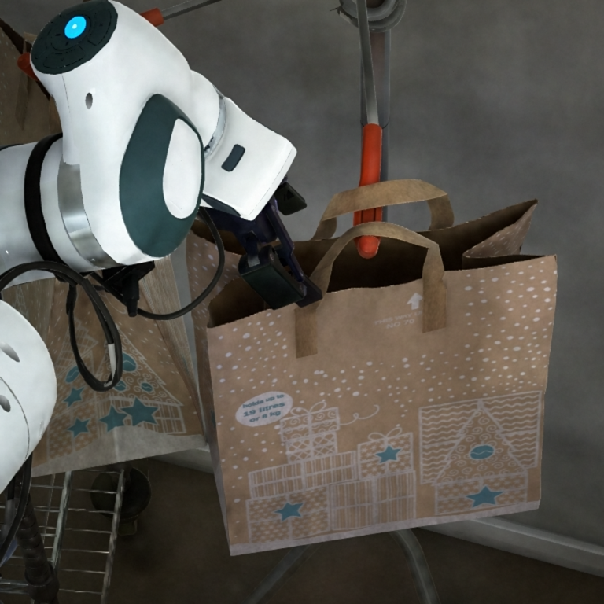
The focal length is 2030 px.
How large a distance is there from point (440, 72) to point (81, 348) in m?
0.517

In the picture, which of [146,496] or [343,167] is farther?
[146,496]

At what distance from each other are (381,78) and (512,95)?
0.856 ft

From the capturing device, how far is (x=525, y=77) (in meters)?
2.096

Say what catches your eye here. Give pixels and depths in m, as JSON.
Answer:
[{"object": "wire rack", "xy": [122, 488], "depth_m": 2.852}, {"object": "pole", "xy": [375, 49], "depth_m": 1.874}]

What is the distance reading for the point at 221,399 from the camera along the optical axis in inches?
68.39

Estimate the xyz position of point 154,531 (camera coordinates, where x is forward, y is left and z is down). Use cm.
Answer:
(305.6, 22.1, 34.4)

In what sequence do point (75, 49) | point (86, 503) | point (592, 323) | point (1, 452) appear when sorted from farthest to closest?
1. point (86, 503)
2. point (592, 323)
3. point (75, 49)
4. point (1, 452)

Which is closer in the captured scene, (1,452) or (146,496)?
(1,452)

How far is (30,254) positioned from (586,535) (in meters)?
1.685

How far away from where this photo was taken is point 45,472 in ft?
6.453

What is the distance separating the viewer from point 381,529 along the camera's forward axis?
194.0 cm

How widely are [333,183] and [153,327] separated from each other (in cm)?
60.7

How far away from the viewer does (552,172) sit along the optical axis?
2.221m

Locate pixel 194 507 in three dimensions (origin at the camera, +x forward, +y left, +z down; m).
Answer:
(3.075, 0.162, 0.311)

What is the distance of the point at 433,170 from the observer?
7.494 feet

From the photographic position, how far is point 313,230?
2.463m

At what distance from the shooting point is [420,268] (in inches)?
71.13
